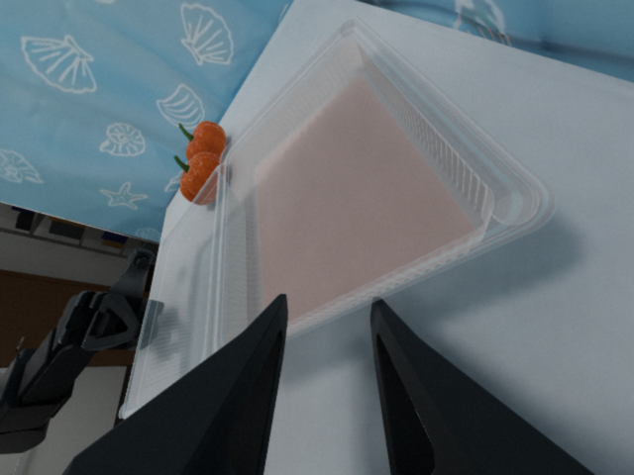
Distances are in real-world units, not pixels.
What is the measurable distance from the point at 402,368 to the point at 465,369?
0.055 m

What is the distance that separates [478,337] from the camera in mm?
103

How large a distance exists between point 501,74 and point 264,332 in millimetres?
175

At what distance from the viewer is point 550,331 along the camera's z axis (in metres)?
0.089

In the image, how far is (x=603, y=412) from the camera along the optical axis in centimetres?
7.5

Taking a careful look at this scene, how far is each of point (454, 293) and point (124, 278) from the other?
42.3 centimetres

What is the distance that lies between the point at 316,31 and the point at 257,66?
0.717ft

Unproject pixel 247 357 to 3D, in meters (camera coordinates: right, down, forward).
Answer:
(-0.018, 0.031, 0.063)

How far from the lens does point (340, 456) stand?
0.127m

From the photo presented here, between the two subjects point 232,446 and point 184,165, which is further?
point 184,165

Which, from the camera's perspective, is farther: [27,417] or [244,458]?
[27,417]

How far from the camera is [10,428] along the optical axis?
410mm

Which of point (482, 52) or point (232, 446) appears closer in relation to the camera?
point (232, 446)

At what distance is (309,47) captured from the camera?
1.114 ft

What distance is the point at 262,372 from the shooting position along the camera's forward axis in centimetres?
9.1

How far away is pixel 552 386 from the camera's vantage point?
8.4 cm

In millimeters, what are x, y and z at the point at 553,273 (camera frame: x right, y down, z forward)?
(90, 14, 93)

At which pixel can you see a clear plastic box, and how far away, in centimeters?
[375,180], 16.5 centimeters
